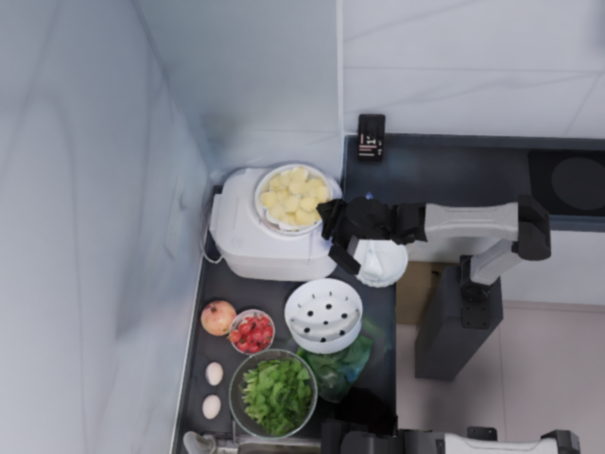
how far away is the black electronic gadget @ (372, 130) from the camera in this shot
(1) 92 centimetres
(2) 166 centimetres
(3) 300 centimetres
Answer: 2
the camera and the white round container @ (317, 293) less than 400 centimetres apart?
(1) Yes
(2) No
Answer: 1
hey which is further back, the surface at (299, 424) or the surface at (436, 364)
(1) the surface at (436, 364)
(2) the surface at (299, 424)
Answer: 1
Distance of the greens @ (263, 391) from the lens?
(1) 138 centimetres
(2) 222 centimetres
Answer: 1
